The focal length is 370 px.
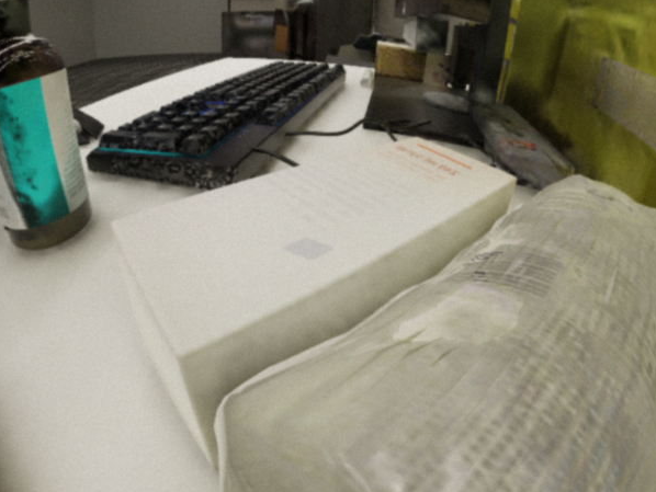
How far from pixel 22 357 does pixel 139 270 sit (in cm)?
9.4

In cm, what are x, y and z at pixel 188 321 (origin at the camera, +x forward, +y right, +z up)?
(6.5, -2.6, -1.5)

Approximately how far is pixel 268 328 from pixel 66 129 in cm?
16.2

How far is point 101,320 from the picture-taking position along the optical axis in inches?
5.17

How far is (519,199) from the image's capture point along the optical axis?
0.262 metres

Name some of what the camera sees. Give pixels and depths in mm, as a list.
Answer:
- keyboard (182, 149): 221 mm
- dark bottle (17, 160): 128 mm

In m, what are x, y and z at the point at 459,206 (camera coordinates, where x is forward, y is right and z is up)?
(0.113, 0.042, 0.012)

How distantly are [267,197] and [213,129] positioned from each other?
155 mm

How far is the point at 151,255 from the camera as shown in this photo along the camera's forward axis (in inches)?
3.17

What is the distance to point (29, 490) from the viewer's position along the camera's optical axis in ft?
0.225

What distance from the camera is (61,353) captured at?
4.48 inches

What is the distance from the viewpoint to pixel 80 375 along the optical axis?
0.356 feet

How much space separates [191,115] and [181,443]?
24.8 centimetres

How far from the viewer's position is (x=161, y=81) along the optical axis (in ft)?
1.781

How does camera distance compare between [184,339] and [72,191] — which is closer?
[184,339]

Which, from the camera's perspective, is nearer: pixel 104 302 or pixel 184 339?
pixel 184 339

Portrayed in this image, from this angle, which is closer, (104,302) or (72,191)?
(104,302)

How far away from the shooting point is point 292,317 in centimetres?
7.5
